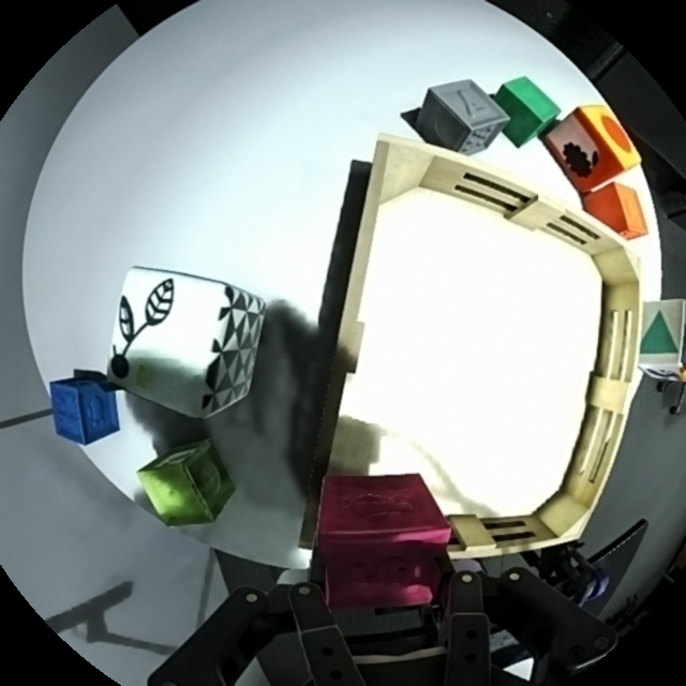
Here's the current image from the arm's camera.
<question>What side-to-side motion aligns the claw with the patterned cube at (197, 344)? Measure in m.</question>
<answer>0.093 m left</answer>
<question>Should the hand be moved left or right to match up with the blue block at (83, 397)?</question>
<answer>left</answer>
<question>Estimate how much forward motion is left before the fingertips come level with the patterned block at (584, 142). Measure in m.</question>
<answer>0.045 m</answer>
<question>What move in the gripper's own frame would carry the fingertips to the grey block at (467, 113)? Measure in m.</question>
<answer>0.084 m right, 0.284 m up and 0.047 m forward</answer>
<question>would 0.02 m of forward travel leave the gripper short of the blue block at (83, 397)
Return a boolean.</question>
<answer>true</answer>
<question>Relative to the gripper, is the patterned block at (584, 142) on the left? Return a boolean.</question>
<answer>false</answer>
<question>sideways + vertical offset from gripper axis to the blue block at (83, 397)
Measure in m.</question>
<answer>0.248 m left and 0.050 m up</answer>
